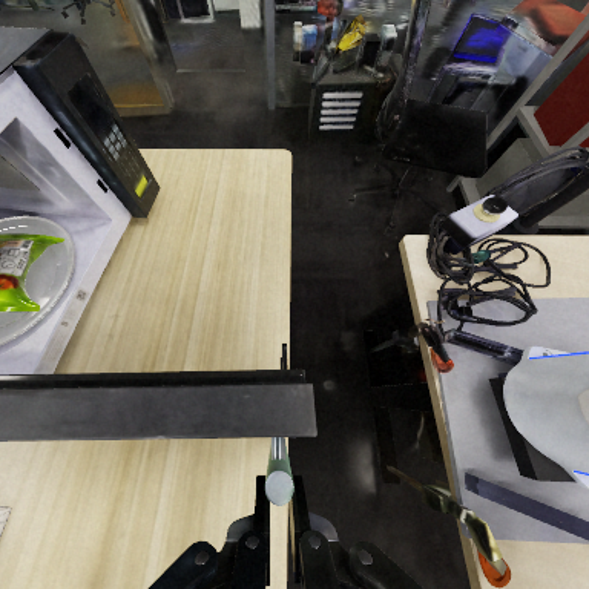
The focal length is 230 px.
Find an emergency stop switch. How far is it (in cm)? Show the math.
Pixel: (491, 207)
Opposite edges: (468, 205), (485, 239)
Apparent span = √((485 - 468)² + (239 - 205)²) = 38 px
Real span ≈ 8.1 cm
Distance = focal length × real span / apparent span = 230 × 8.1 / 38 = 49.0 cm
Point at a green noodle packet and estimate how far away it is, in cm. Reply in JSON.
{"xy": [0, 276], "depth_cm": 33.7}
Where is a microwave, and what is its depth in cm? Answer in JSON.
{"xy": [36, 126], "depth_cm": 28.6}
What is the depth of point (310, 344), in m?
1.27
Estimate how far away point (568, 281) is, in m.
0.50
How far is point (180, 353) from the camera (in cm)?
37.5
